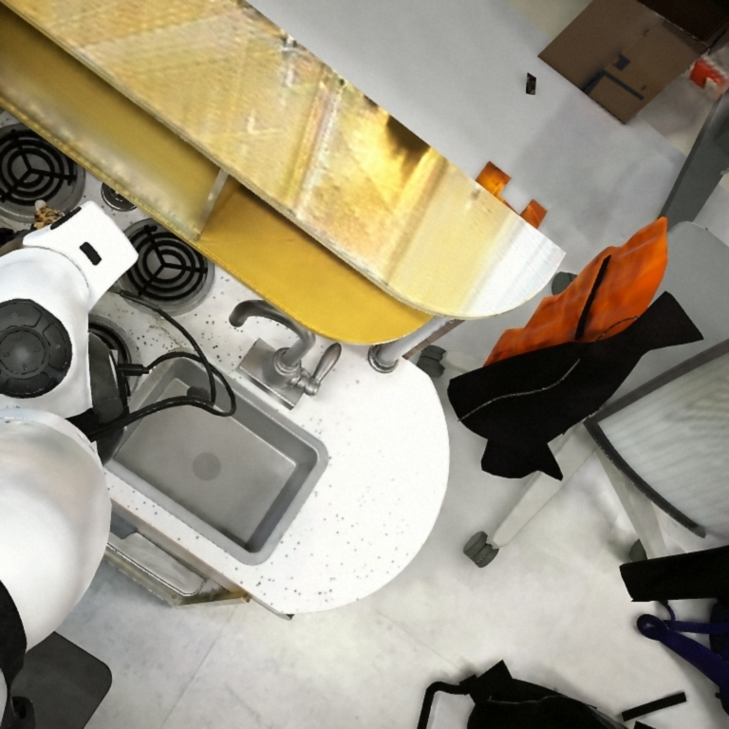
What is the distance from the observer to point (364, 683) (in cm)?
175.7

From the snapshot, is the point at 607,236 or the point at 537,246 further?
the point at 607,236

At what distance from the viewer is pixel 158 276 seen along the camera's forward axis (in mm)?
1220

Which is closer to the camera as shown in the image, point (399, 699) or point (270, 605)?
point (270, 605)

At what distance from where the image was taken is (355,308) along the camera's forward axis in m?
1.038

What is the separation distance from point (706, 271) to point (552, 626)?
0.771 m

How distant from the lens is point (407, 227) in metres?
0.881

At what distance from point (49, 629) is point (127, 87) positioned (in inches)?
20.77

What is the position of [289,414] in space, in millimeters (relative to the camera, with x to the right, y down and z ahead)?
(-98, 65, 1239)

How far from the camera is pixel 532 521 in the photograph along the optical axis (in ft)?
6.439

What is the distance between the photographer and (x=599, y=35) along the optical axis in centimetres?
213.8

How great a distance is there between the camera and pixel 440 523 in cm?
189.1

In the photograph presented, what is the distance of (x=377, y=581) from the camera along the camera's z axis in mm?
1222

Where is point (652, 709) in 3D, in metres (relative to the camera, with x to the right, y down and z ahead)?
(0.592, 0.709, 1.938)

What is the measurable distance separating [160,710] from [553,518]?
87.2cm

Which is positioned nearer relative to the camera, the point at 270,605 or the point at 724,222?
the point at 270,605

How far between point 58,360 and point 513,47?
1854 millimetres
